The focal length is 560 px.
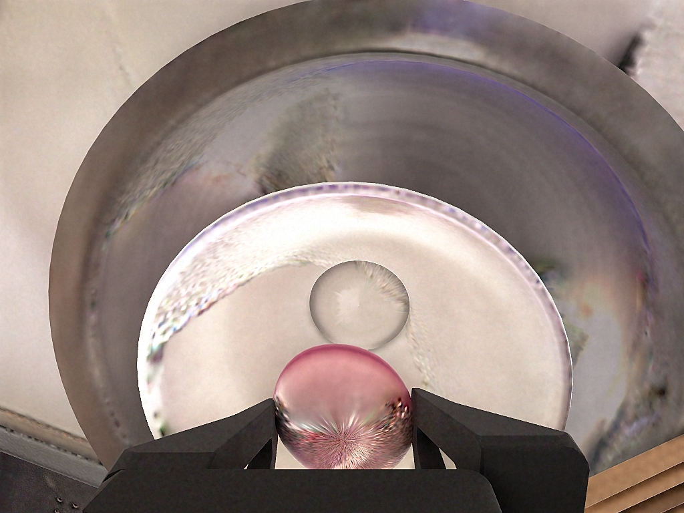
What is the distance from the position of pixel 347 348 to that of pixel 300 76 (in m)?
0.085

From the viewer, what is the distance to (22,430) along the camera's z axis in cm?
29.1

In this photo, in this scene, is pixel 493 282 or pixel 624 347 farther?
pixel 624 347

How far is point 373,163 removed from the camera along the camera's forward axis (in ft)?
0.729

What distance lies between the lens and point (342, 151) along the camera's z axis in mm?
221

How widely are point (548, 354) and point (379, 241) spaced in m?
0.072

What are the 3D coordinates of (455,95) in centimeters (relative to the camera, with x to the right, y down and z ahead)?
(4.0, -5.6, 19.6)

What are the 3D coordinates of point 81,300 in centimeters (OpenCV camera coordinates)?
(-8.2, 1.4, 17.6)

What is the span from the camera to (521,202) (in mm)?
218

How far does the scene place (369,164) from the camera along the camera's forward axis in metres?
0.223

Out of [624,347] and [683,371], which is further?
[624,347]

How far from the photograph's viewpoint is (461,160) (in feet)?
0.710

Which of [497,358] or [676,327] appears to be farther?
[497,358]

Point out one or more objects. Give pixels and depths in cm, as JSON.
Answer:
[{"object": "small pink onion", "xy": [351, 396], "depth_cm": 16.3}]

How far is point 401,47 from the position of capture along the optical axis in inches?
5.56

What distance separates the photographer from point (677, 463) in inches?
6.47

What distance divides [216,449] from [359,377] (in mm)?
64

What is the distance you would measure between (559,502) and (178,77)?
0.133 meters
